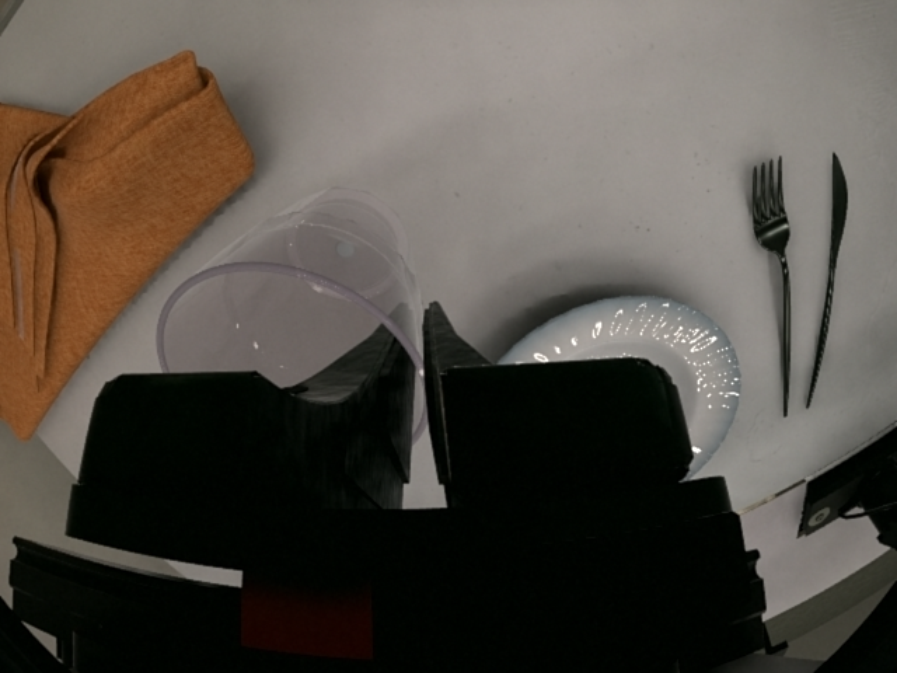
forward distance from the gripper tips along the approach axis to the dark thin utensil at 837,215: 8.6 cm.
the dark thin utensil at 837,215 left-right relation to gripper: Right.
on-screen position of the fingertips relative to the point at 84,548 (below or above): Above.
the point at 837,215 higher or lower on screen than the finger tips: Higher.
